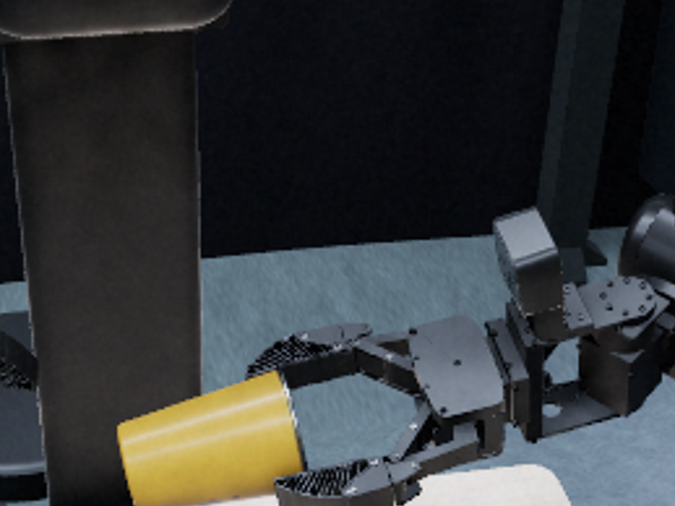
Q1. Confirm or deny: the yellow metal cup is wider than 0.03 meters.
A1. Yes

Q2. Compute the depth of the yellow metal cup in camera coordinates.
A2. About 0.911 meters

Q3. What's the end-to-end length of the yellow metal cup?
A3. About 0.111 meters

